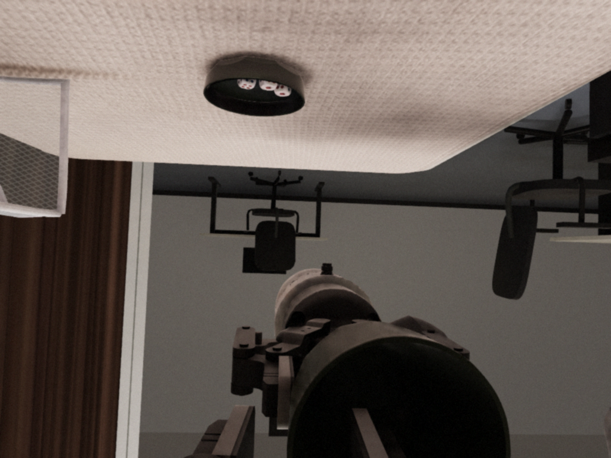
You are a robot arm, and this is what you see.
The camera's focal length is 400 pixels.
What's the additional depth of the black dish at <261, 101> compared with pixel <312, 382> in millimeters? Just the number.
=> 233
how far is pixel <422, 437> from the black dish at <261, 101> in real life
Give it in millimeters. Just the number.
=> 294
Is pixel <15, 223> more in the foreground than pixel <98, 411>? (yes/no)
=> yes
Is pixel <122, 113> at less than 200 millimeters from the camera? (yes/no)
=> no
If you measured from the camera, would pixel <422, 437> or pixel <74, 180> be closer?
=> pixel <422, 437>
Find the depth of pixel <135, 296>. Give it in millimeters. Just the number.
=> 1077
